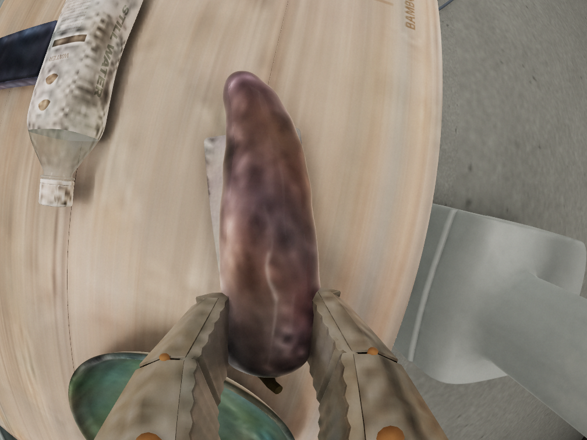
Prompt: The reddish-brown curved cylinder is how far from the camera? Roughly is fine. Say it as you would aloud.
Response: four inches

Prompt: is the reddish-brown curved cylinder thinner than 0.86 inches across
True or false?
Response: false

